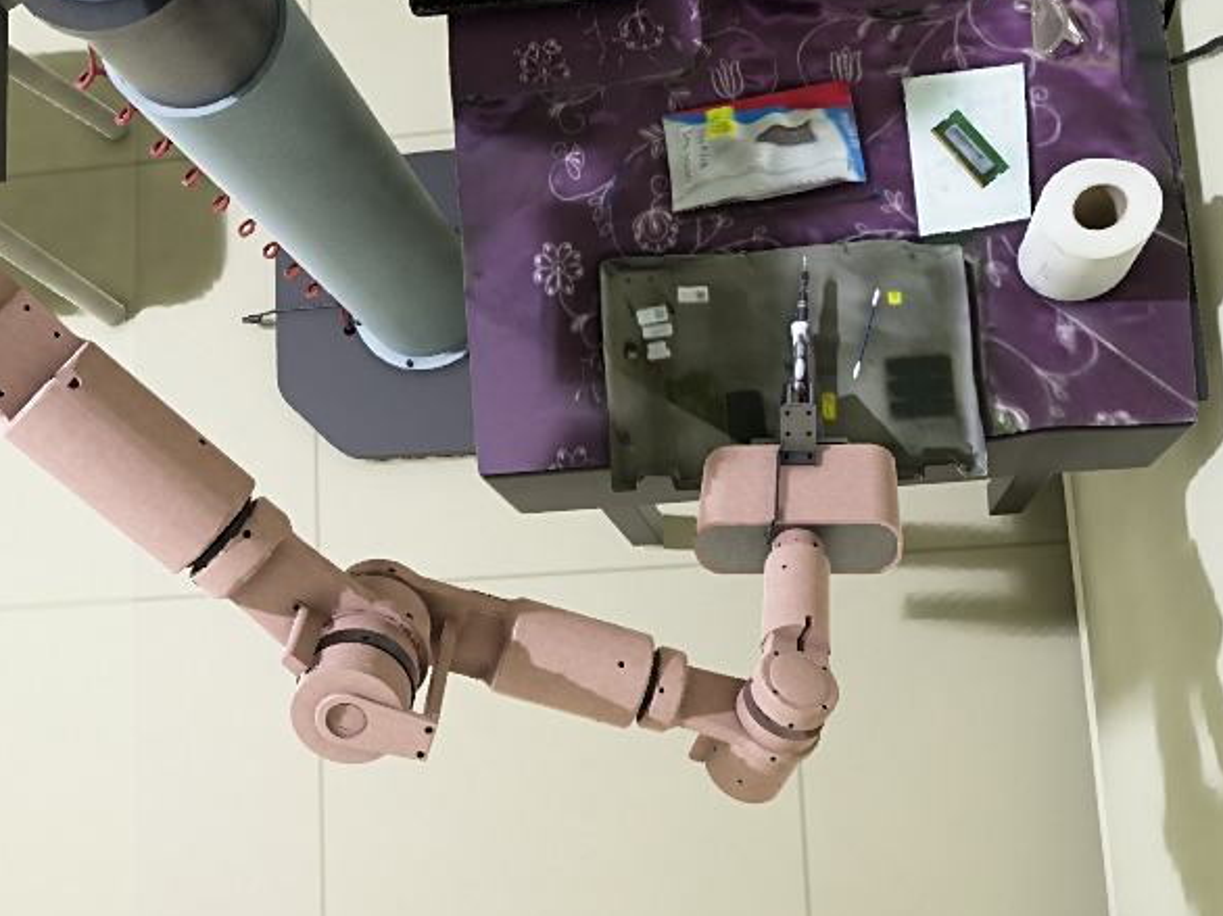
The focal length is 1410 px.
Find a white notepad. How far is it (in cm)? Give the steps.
Position in the image: (996, 109)
Edges: (962, 71), (979, 227)
Size in pixels = √((979 - 962)² + (227 - 71)²) = 157 px
True size ≈ 14.2 cm
Depth = focal length · true size / size in pixels = 1410 · 14.2 / 157 = 127.5 cm
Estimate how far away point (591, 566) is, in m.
1.983
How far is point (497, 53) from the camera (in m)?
1.288
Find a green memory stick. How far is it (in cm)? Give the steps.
Position in the image: (965, 149)
Edges: (943, 119), (995, 177)
Size in pixels = √((995 - 943)² + (177 - 119)²) = 78 px
True size ≈ 6.9 cm
Depth = focal length · true size / size in pixels = 1410 · 6.9 / 78 = 124.7 cm
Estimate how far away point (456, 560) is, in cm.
201.0
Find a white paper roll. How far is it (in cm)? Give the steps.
Position in the image: (1090, 249)
Edges: (1054, 297), (1123, 160)
Size in pixels = √((1123 - 1054)² + (297 - 160)²) = 153 px
True size ≈ 12.2 cm
Depth = focal length · true size / size in pixels = 1410 · 12.2 / 153 = 112.4 cm
